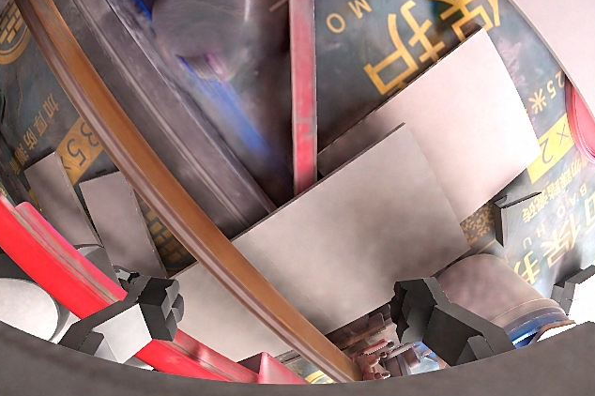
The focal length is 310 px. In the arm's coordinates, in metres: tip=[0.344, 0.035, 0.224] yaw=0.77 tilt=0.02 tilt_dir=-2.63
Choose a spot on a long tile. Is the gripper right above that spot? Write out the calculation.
Long tile: at (369, 216)
Spot straight below the gripper: (294, 136)
Error right in the image ~ 0.093 m
Error up in the image ~ -0.096 m
Image right, in the arm's axes = (cos(yaw), sin(yaw)) = (cos(0.77), sin(0.77)) = (0.718, 0.696)
Image up, in the arm's axes = (-sin(yaw), cos(yaw)) = (-0.696, 0.718)
Move = error right * image right + error up * image up = 0.093 * (0.718, 0.696) + (-0.096) * (-0.696, 0.718) = (0.134, -0.004) m
New position = tip + move = (0.344, 0.035) + (0.134, -0.004) = (0.478, 0.031) m
Distance to move = sqrt(0.134**2 + (-0.004)**2) = 0.134 m
Lined up (within 0.02 m)? 0.134 >= 0.02, so no
